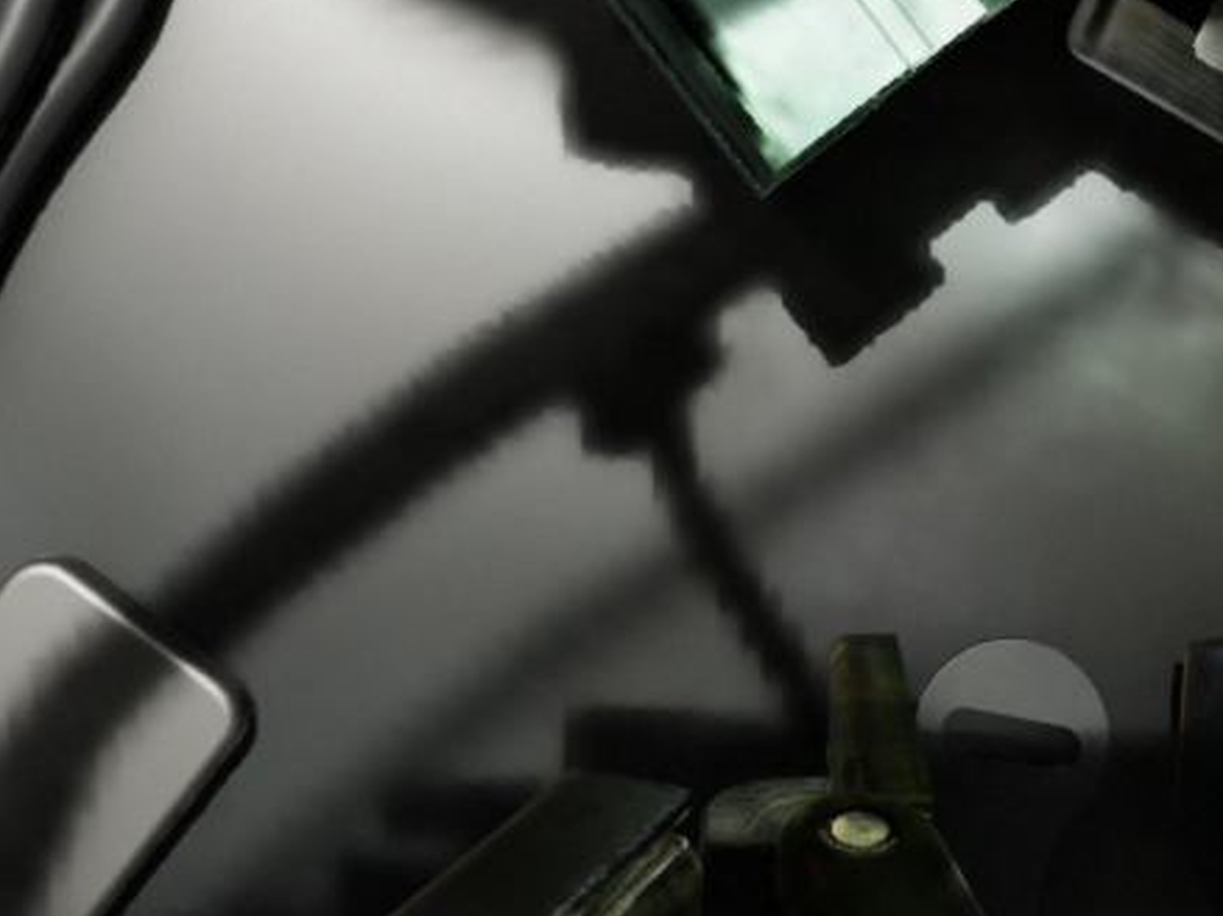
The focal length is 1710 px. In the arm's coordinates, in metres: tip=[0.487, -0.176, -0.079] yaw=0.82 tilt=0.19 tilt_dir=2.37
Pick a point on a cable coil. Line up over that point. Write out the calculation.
Cable coil: pixel (12, 118)
Where the gripper would land: (1017, 695)
Gap right in the image ≈ -0.103 m
Gap up in the image ≈ 0.058 m
Image right, in the arm's axes = (cos(yaw), sin(yaw)) = (cos(0.82), sin(0.82)) = (0.682, 0.731)
Image up, in the arm's axes = (-sin(yaw), cos(yaw)) = (-0.731, 0.682)
Move = gap right × image right + gap up × image up = -0.103 × (0.682, 0.731) + 0.058 × (-0.731, 0.682) = (-0.113, -0.036) m
Goal = tip + move = (0.487, -0.176) + (-0.113, -0.036) = (0.374, -0.212) m
Distance to move = √((-0.113)² + (-0.036)²) = 0.119 m
Lined up before moving (within 0.02 m)? 0.119 ≥ 0.02, so no
